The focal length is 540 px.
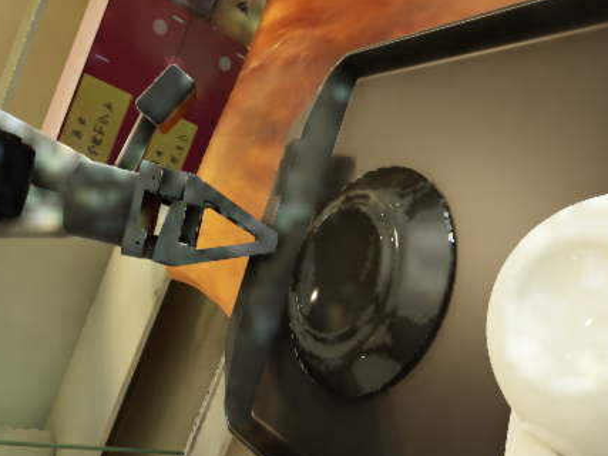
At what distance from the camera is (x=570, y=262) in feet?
0.502

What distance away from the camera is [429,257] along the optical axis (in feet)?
0.967

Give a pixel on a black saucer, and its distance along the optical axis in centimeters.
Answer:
[382, 317], 29.9 centimeters

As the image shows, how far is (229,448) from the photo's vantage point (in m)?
1.149

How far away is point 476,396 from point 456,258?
0.077 m

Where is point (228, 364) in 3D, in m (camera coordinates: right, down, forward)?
(-0.057, 0.106, 0.421)

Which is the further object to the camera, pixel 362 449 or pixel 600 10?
pixel 362 449

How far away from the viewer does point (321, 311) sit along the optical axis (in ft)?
1.135

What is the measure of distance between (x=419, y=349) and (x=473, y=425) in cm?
5.3

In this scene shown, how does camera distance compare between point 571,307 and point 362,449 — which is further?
point 362,449

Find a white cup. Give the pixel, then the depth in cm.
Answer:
[594, 299], 14.3 cm

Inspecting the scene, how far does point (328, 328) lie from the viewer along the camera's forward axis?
1.098 feet

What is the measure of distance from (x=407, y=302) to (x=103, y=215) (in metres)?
0.226

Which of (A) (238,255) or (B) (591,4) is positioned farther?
(A) (238,255)

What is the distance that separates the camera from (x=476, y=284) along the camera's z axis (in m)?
0.275

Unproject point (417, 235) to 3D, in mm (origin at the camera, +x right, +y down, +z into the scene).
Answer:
(65, 5, 302)

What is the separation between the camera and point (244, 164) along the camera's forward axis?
26.70 inches

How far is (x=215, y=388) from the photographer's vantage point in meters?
1.190

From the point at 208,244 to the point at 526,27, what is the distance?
47.9 centimetres
